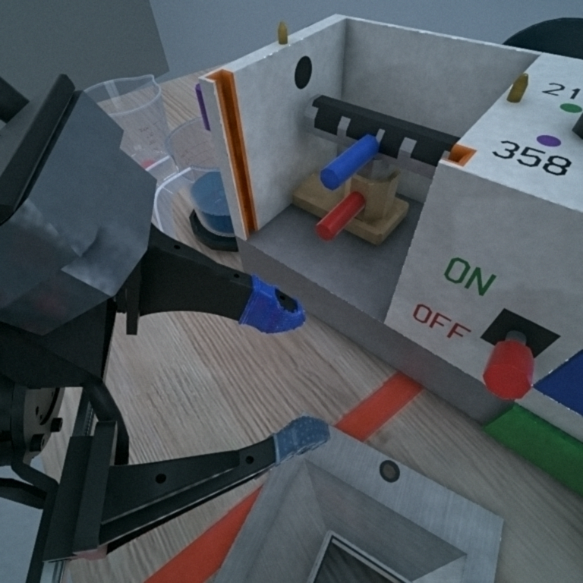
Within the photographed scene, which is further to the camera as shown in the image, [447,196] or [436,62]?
[436,62]

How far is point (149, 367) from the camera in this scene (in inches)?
10.63

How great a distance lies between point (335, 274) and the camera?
0.836 ft

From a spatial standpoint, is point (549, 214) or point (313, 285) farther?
point (313, 285)

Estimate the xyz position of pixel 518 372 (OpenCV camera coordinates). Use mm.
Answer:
(85, 30, 127)

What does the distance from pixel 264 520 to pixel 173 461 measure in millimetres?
137

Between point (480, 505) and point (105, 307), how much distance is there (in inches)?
9.29

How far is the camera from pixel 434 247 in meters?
0.160

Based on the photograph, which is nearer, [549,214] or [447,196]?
[549,214]

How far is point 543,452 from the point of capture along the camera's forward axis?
0.652ft

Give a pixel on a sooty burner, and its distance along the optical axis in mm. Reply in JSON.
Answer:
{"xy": [404, 140], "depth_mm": 211}

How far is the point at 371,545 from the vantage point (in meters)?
0.182

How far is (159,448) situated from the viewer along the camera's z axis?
9.18 inches

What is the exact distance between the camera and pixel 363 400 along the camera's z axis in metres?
0.247

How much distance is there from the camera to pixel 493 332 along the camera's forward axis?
0.170m

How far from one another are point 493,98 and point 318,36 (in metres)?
0.122

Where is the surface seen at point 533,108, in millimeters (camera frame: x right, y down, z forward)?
(109, -83, 153)

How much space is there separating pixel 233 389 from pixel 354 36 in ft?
0.906
